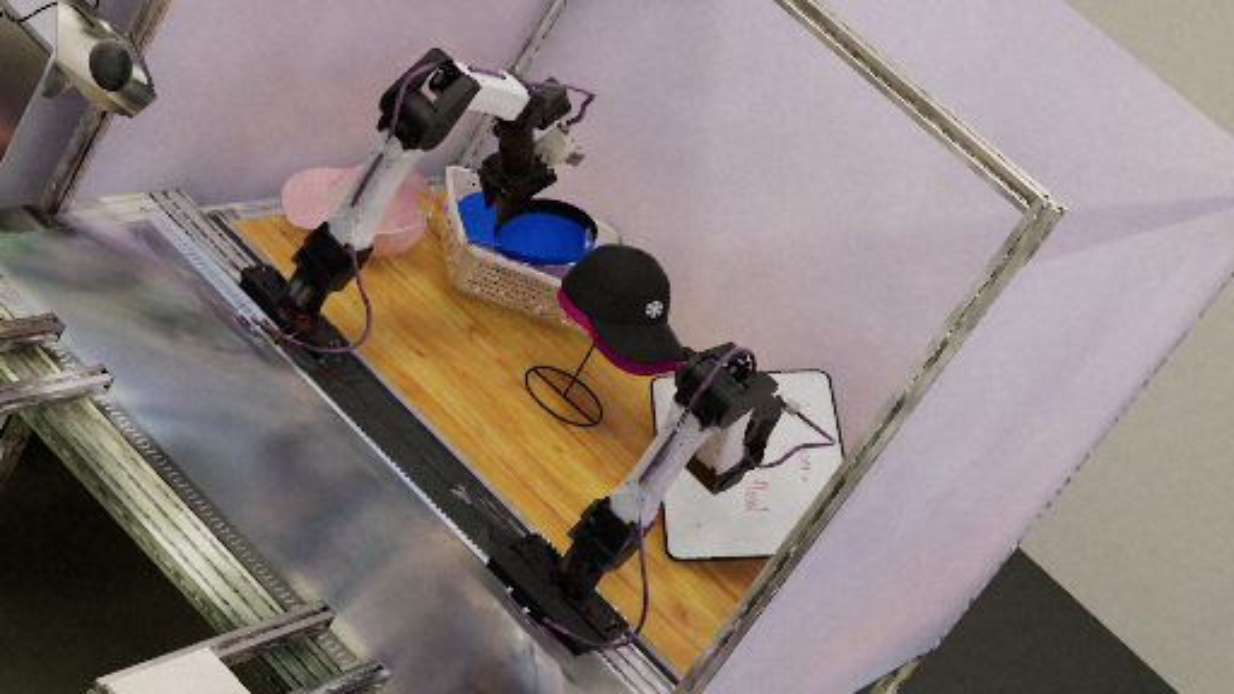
Operator: So how long's the black hat at 615,285 in m?
Robot: 0.23
Operator: how far between the black hat at 615,285 and the white plastic basket at 451,239
I need it in m.
Robot: 0.40
Operator: Depth estimate for the black hat at 615,285, please. I need it in m.
Robot: 3.70
